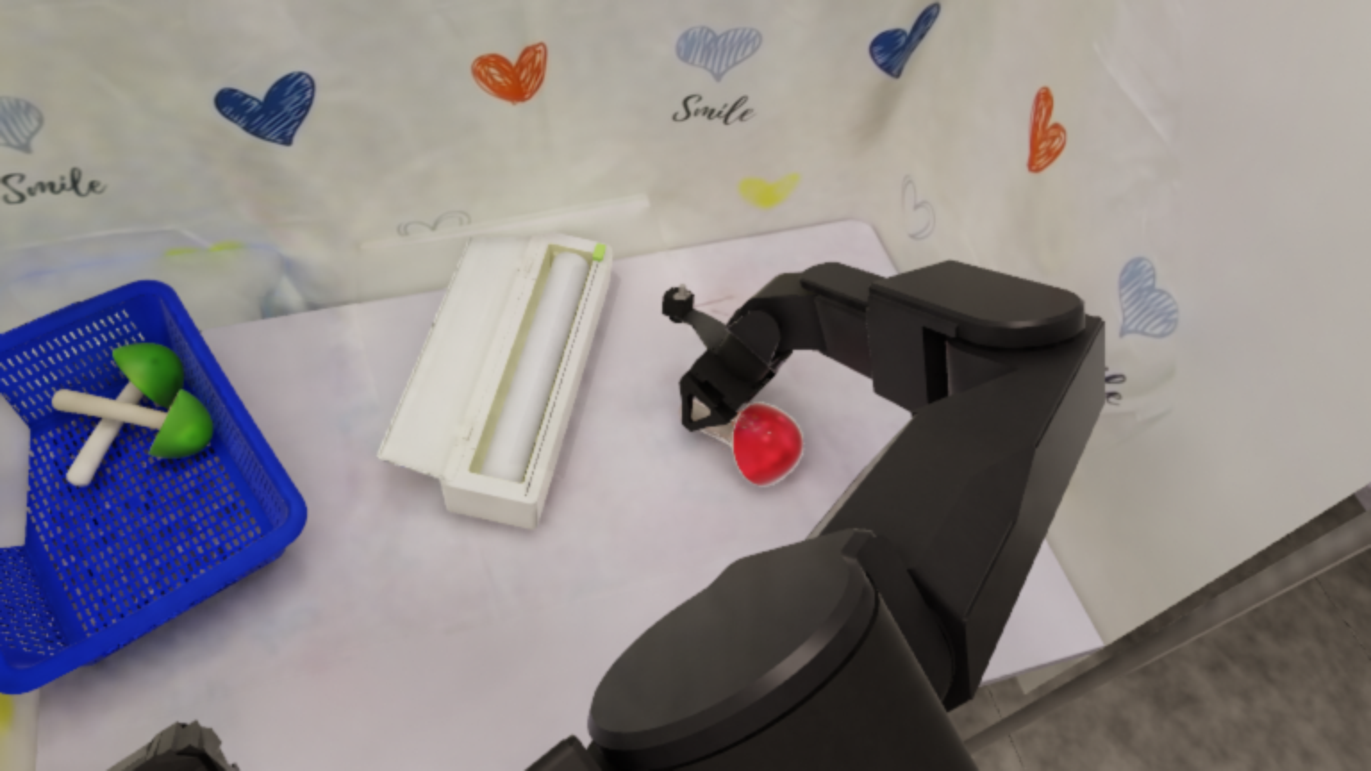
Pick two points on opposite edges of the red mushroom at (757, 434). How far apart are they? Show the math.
Real size ≈ 7.4 cm
Edge pixels: (735, 459), (781, 409)
Size in the image = √((781 - 735)² + (459 - 409)²) = 68 px
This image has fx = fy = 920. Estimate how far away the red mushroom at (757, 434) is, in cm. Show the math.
Depth = focal length · real size / size in the image = 920 · 7.4 / 68 = 100.1 cm
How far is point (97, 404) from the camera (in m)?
0.902
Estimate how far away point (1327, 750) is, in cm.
170.6
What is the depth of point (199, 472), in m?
0.931
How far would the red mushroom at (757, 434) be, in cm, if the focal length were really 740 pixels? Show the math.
Depth = focal length · real size / size in the image = 740 · 7.4 / 68 = 80.5 cm
